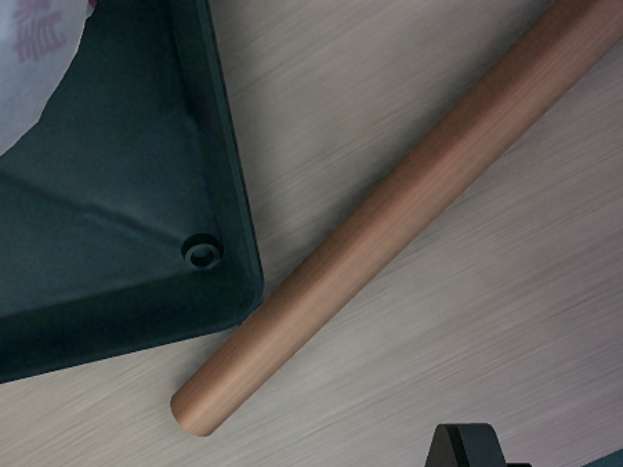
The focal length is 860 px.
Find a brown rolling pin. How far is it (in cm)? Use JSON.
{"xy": [510, 109], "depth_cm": 27.2}
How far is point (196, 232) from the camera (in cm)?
31.1
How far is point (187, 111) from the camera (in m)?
0.277
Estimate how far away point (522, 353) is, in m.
0.387
